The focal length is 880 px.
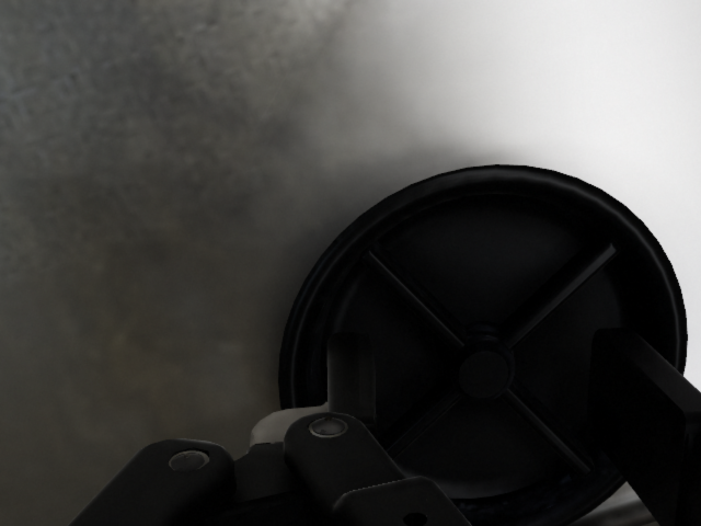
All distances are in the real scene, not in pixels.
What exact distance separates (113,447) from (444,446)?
75mm

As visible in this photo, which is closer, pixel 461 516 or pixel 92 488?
pixel 461 516

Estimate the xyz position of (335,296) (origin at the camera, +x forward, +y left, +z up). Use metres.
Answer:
(0.182, 0.003, -0.007)

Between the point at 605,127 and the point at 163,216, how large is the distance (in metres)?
0.095

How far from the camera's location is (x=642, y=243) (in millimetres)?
168

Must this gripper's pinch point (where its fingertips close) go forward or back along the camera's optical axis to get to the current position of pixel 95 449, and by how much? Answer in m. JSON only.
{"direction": "forward", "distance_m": 0.030}

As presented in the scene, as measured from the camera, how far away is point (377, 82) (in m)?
0.182

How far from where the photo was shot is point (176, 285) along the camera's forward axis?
0.630 ft

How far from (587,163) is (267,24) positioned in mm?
73

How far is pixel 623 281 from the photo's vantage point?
0.184 m

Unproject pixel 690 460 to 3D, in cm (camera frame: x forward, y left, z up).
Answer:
(13.3, -5.1, -3.0)

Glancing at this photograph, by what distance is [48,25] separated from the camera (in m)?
0.175

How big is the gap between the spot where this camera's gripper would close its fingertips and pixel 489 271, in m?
0.023

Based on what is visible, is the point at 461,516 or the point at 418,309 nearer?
the point at 461,516

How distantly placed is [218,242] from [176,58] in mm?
39

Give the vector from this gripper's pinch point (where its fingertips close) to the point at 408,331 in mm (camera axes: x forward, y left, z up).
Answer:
(15, 13, 7)

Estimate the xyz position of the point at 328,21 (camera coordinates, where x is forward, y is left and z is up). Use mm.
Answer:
(178, 5, 49)

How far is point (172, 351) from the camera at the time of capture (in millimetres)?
196

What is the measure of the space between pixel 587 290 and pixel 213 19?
95mm

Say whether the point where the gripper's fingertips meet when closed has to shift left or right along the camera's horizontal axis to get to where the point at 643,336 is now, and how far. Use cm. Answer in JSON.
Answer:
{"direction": "right", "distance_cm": 3.7}

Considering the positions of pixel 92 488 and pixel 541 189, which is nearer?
pixel 541 189

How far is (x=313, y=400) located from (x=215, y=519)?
2.71 inches

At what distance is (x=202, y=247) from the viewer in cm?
19.0

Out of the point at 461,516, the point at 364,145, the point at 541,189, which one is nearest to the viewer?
the point at 461,516

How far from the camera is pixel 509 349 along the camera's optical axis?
17.7cm

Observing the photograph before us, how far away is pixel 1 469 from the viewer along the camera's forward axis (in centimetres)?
20.1

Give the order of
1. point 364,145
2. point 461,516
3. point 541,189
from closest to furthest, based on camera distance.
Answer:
point 461,516 → point 541,189 → point 364,145
